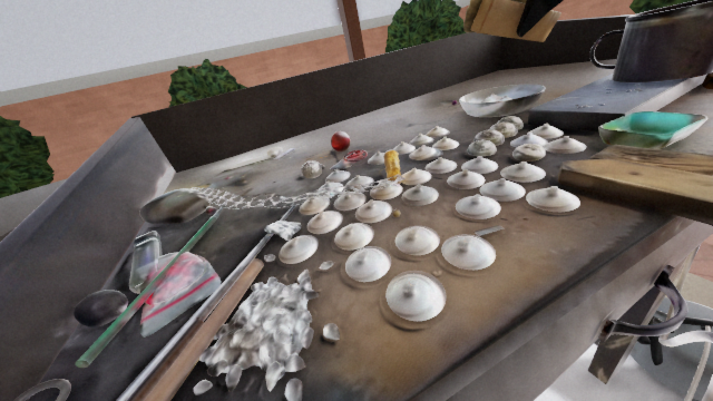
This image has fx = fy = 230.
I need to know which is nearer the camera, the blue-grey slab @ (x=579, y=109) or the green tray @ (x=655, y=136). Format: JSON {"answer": "green tray"}
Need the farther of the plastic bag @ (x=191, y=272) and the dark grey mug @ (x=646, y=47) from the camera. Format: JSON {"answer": "dark grey mug"}
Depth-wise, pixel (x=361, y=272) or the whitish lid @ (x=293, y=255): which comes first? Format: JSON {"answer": "pixel (x=361, y=272)"}
